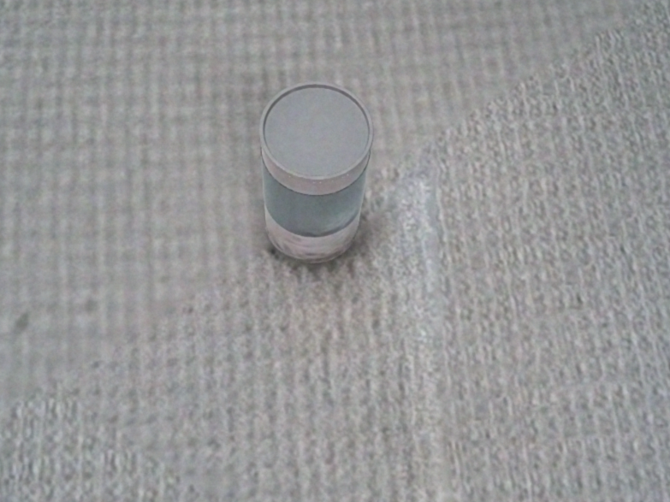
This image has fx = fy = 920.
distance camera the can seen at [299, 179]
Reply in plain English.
Roughly 0.325 metres.
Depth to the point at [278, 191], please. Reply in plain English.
I'd say 0.343 metres.
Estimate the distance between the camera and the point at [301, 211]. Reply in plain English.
About 0.348 metres.
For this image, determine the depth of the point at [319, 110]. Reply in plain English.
It's roughly 0.337 metres from the lens.
